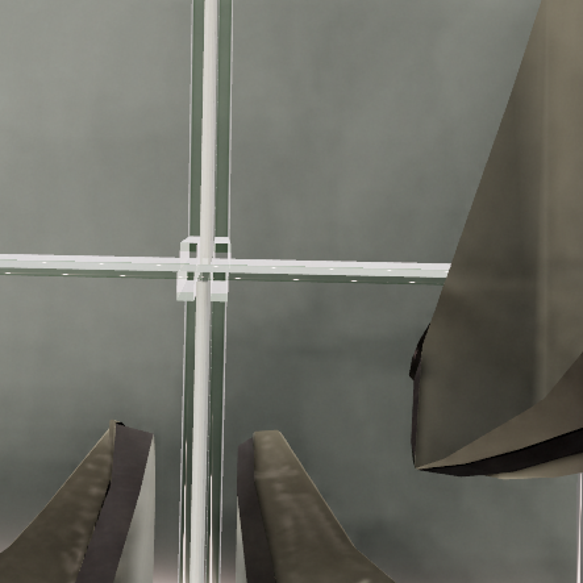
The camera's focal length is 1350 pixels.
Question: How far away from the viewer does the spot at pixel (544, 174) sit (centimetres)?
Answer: About 10.9 centimetres.

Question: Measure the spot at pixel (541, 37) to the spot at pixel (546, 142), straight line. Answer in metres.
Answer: About 0.011 metres.

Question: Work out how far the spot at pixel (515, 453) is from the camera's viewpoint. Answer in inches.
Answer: About 4.6 inches.

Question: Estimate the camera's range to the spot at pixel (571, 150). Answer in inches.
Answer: About 3.9 inches.

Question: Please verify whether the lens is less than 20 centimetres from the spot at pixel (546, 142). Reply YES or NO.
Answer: YES.

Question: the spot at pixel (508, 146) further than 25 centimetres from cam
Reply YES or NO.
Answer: NO.

